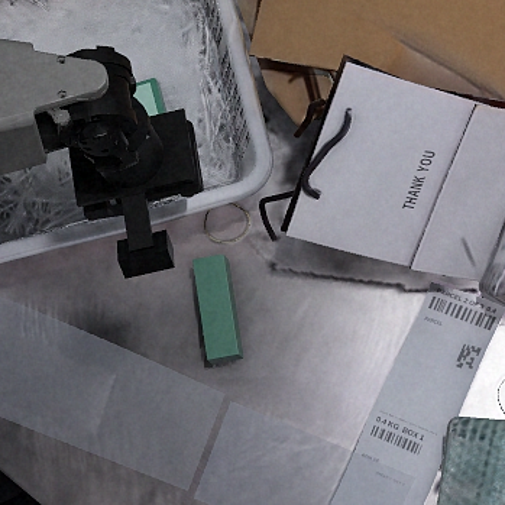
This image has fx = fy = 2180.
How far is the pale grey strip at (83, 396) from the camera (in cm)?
202.1
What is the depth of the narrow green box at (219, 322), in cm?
205.7
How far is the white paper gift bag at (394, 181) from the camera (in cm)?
202.3
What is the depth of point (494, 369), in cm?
204.7
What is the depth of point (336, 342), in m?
2.057
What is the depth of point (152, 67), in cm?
207.2
